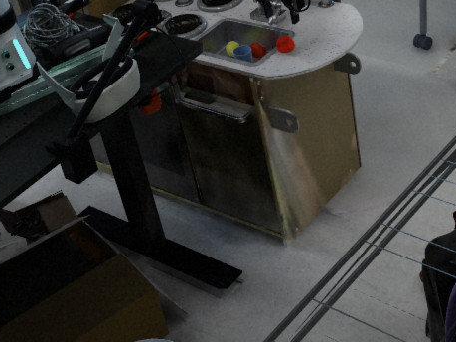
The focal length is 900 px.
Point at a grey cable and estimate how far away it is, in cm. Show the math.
Pixel: (50, 40)
Edges: (23, 33), (67, 14)
Size in the image = sqrt((67 - 23)**2 + (33 - 14)**2) = 48 px
Real size ~ 11.7 cm
Depth = focal length * real size / size in the image = 900 * 11.7 / 48 = 219.4 cm
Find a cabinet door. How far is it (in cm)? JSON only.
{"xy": [221, 164], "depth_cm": 250.4}
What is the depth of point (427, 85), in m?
3.053
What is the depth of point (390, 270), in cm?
235.9
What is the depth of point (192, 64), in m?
2.329
